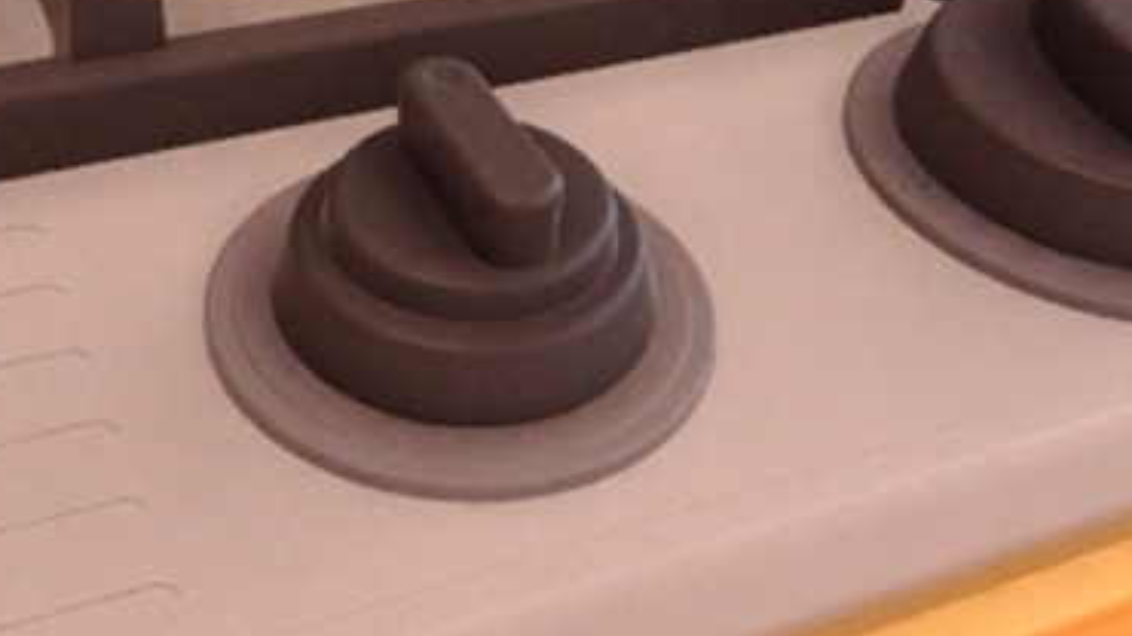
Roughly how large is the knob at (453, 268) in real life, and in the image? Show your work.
Physical span ≈ 3.3 cm
Edge pixels: (330, 165), (603, 394)
Span in pixels = sqrt((603 - 330)^2 + (394 - 165)^2) = 356 px
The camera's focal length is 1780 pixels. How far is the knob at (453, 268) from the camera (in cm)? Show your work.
Depth = focal length * physical span / span in pixels = 1780 * 3.3 / 356 = 16.5 cm
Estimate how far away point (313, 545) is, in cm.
14.6
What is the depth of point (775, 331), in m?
0.17
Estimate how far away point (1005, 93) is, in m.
0.19
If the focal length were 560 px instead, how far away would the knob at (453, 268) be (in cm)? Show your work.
Depth = focal length * physical span / span in pixels = 560 * 3.3 / 356 = 5.2 cm
